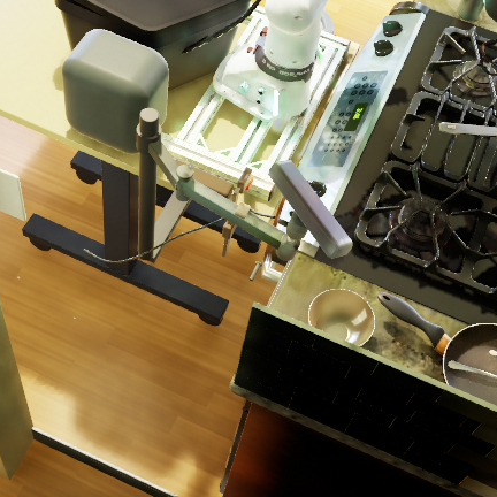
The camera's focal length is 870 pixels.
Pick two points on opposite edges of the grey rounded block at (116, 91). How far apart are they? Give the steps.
True span ≈ 25.0 cm
Edges: (62, 68), (166, 113)
Span in the image = √((166 − 62)² + (113 − 68)²) = 113 px
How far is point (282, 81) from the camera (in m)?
1.862
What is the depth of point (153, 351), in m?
2.564
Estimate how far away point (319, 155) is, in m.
1.883
